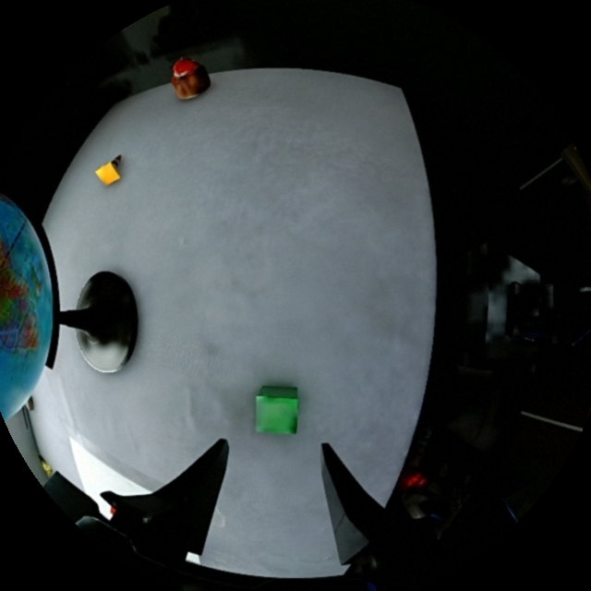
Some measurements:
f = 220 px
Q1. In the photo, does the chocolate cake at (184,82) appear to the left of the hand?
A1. Yes.

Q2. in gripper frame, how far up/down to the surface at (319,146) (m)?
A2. Up 0.219 meters.

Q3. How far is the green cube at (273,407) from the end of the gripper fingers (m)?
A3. 0.028 meters.

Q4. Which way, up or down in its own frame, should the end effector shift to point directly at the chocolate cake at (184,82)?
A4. Up.

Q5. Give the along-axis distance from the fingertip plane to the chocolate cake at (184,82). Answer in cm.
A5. 14.7 centimeters.

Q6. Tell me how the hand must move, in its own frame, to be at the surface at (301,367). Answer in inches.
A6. Right 0.7 inches; up 0.9 inches; forward 2.3 inches.

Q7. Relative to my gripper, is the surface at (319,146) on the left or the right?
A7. Right.

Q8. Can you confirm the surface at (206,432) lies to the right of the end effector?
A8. No.

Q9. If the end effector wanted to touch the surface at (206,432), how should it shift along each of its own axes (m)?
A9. Left 0.063 meters; down 0.035 meters; forward 0.037 meters.

